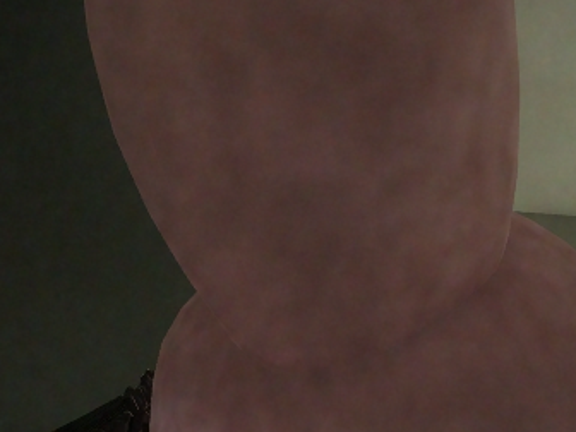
Input: What's the distance from my viewpoint to pixel [424, 309]?
[A] 3.0 centimeters
[B] 19.4 centimeters
[C] 10.4 centimeters
[D] 5.6 centimeters
Output: D
Input: Pick the nearer of pixel [150, 81] and pixel [559, 146].
[A] pixel [559, 146]
[B] pixel [150, 81]
Output: B
Input: For the log: distance between pixel [559, 146] and pixel [210, 295]?
[A] 22.9 centimeters
[B] 14.5 centimeters
Output: A
Input: Estimate the distance between the camera and pixel [323, 146].
[A] 7.6 centimeters
[B] 3.9 centimeters
[C] 14.8 centimeters
Output: B
Input: Along the viewing direction, how far away is pixel [213, 182]?
[A] 2.7 centimeters
[B] 6.0 centimeters
[C] 4.0 centimeters
Output: C
